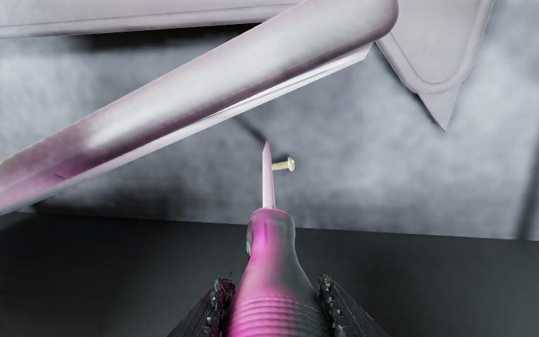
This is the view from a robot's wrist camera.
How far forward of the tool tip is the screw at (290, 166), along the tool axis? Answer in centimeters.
17.0 cm
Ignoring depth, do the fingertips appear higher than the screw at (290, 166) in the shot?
no
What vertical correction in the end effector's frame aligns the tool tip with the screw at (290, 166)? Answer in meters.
down: 0.027 m
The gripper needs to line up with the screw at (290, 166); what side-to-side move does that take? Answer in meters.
right: 0.015 m
